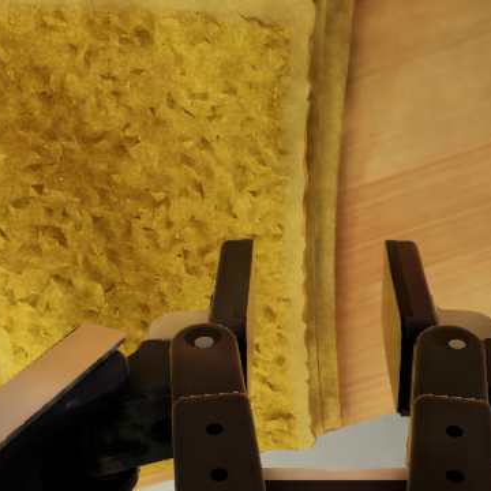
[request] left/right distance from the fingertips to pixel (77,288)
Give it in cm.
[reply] left: 6.1 centimeters
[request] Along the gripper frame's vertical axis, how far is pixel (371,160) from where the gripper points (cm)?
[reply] up: 0.8 centimeters
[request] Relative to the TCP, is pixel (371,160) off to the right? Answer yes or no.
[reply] yes
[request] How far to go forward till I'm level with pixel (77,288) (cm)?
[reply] 2.0 centimeters
